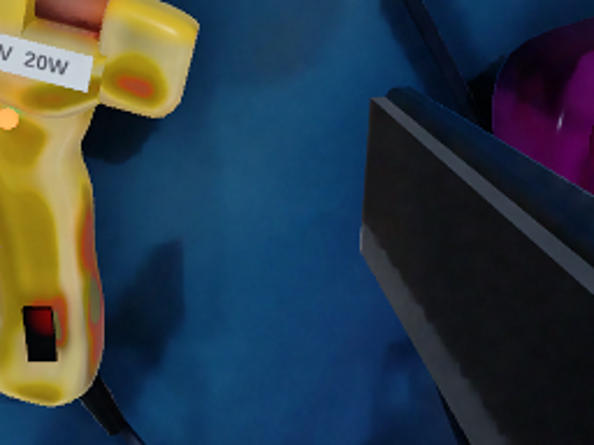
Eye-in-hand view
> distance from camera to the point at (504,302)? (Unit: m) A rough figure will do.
0.06 meters.
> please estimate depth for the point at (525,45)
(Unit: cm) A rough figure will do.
14 centimeters.
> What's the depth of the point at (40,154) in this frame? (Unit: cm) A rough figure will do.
12 centimeters.
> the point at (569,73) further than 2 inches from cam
Yes.
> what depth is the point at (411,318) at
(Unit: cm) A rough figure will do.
8 centimeters.
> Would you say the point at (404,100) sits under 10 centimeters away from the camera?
Yes.
